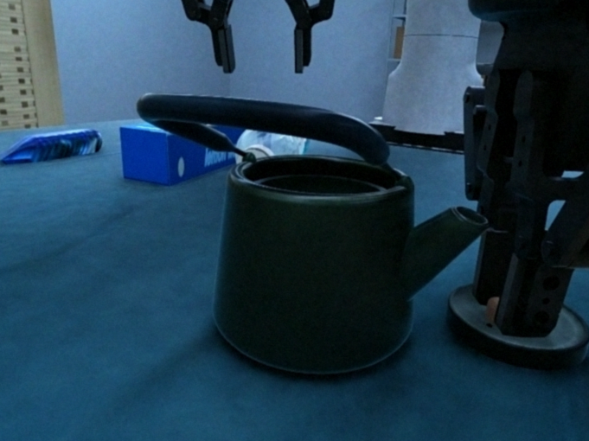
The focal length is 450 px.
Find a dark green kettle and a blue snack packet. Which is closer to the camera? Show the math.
Dark green kettle: at (355, 274), depth ~ 15.8 cm
Blue snack packet: at (59, 147), depth ~ 47.9 cm
Comparison: 15.8 < 47.9
Answer: dark green kettle
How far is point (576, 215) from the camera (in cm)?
14.0
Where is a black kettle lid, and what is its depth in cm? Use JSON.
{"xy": [572, 337], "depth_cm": 18.8}
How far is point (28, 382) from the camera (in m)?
0.158
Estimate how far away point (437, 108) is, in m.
0.670
